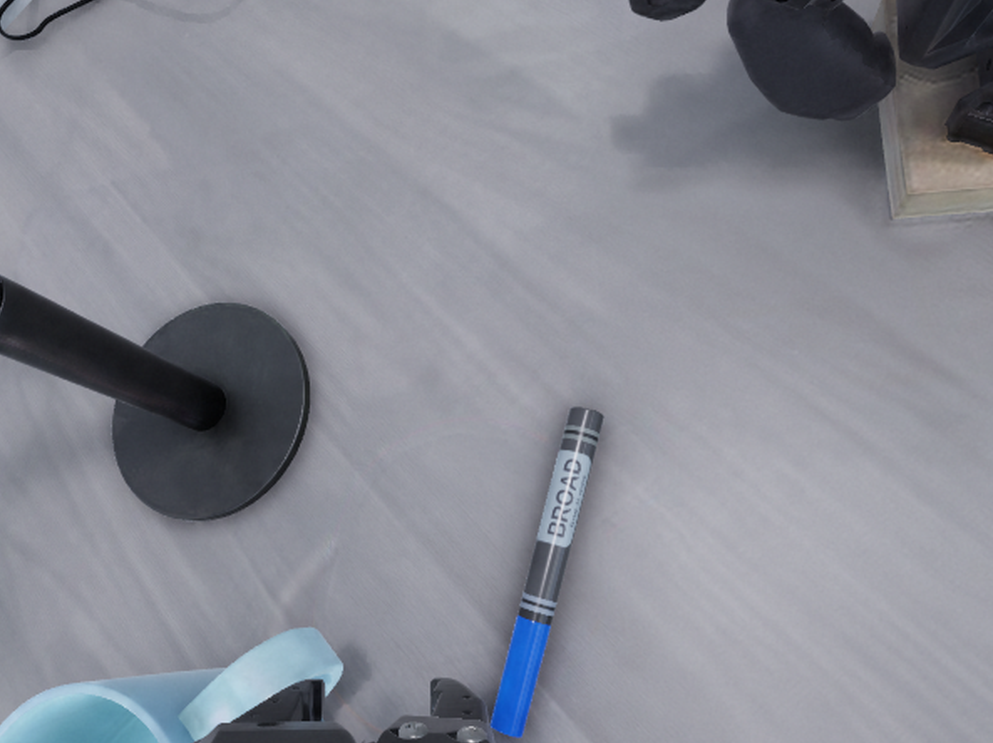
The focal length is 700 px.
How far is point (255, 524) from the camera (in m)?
0.354
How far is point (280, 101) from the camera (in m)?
0.419
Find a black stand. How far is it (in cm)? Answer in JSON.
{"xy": [174, 414], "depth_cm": 34.1}
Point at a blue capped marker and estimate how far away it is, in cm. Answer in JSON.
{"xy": [576, 464], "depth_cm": 29.4}
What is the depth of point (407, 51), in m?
0.396
